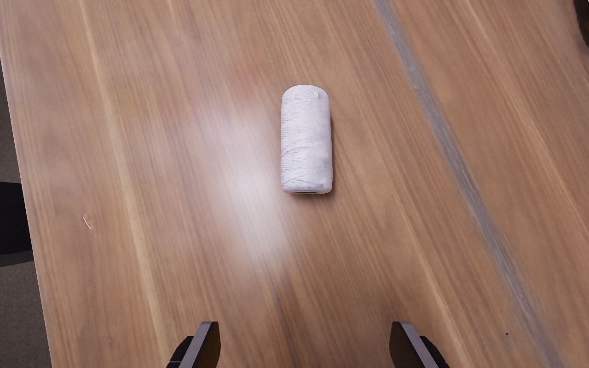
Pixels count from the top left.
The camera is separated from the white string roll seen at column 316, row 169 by 17cm.
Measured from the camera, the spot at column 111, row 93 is 24cm away.
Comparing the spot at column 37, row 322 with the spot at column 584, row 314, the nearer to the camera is the spot at column 584, row 314.
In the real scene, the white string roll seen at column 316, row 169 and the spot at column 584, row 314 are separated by 31cm, point to point.
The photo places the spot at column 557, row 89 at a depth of 23cm.
